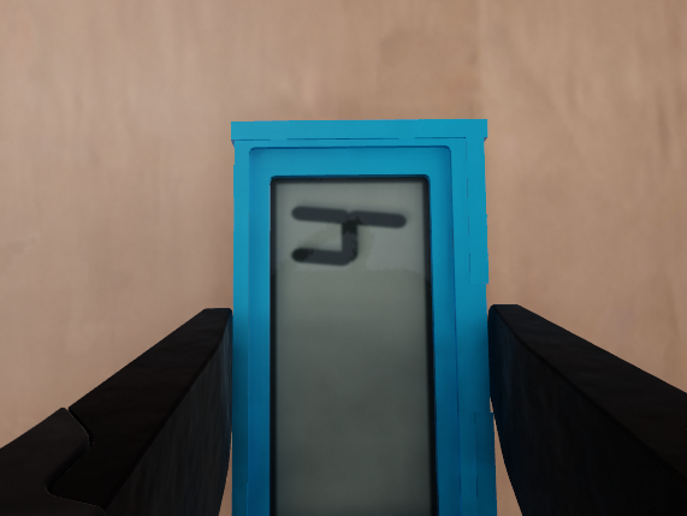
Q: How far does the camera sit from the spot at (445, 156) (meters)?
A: 0.109 m, roughly.
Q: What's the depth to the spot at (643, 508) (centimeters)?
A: Roughly 7.0 cm.
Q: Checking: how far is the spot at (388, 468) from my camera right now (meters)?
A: Close to 0.105 m.
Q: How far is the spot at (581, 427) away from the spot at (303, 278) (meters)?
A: My estimate is 0.042 m.
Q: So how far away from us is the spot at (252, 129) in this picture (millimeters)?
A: Close to 107 mm.
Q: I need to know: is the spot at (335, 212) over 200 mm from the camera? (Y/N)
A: N
